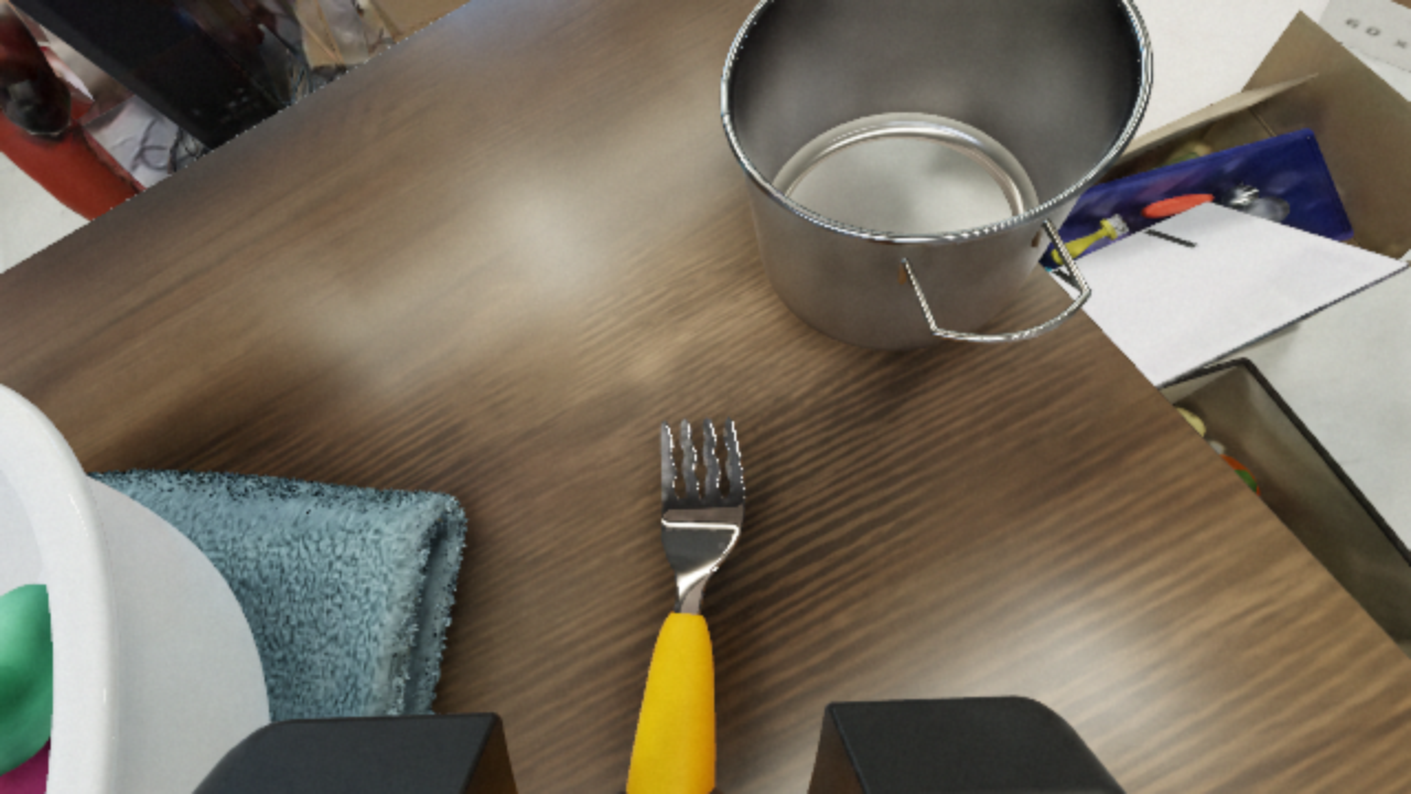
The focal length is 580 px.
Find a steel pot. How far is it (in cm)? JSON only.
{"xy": [944, 151], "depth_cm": 20.2}
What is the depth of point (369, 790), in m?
0.040
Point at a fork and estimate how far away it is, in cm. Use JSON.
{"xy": [688, 528], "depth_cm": 16.5}
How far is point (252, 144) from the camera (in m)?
0.278
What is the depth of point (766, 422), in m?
0.183
